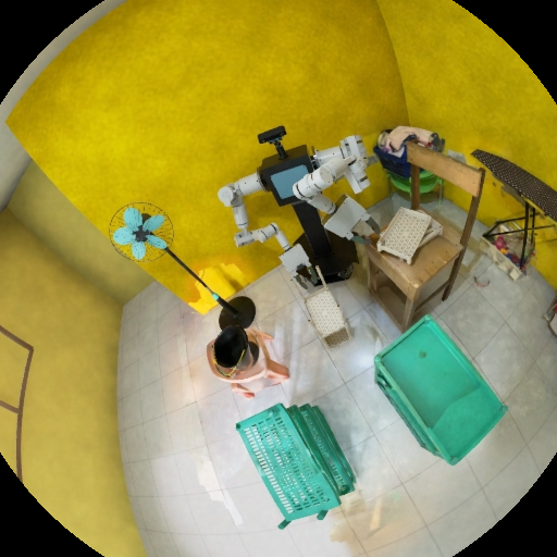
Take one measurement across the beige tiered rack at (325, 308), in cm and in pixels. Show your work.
Real span ≈ 19.1 cm
Edge pixels: (310, 316), (336, 302)
Span in pixels = √((336 - 310)² + (316 - 302)²) = 30 px
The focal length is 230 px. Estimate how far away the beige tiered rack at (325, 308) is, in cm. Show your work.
Distance from the camera = focal length · real span / span in pixels = 230 · 19.1 / 30 = 146.4 cm
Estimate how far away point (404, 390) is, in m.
0.728
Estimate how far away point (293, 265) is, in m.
1.414
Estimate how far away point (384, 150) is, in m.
1.564
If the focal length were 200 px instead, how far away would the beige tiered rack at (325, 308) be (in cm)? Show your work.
Distance from the camera = focal length · real span / span in pixels = 200 · 19.1 / 30 = 127.3 cm
